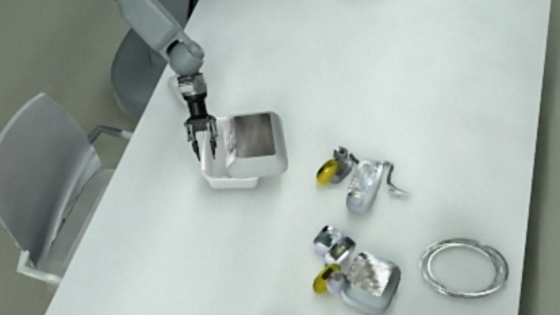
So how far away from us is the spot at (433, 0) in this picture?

Close to 2.63 meters.

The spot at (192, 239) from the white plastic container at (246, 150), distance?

0.29 meters

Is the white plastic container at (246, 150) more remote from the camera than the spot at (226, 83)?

No

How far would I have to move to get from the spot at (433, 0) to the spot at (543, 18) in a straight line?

It's about 0.37 meters.

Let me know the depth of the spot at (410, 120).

Approximately 2.33 meters.

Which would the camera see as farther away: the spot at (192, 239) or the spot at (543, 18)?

It would be the spot at (543, 18).

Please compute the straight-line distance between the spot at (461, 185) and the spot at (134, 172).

The distance is about 0.96 meters.

